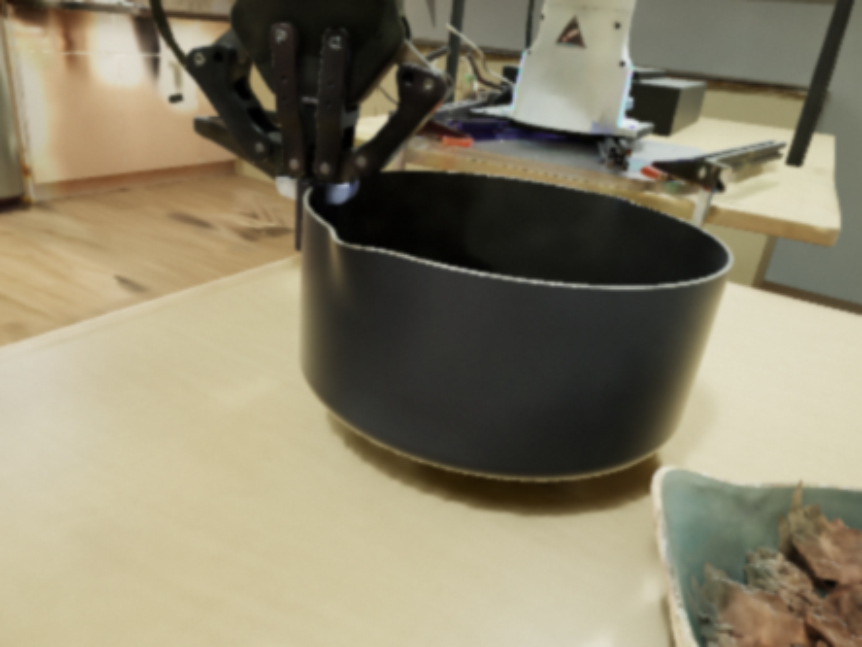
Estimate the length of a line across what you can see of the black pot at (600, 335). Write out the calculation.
True size ~ 17.6 cm
Edges: (299, 293), (702, 360)
Size in the image = sqrt((702 - 299)**2 + (360 - 293)**2) = 409 px
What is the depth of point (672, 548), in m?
0.232
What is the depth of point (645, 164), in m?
0.858
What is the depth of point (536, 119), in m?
0.850
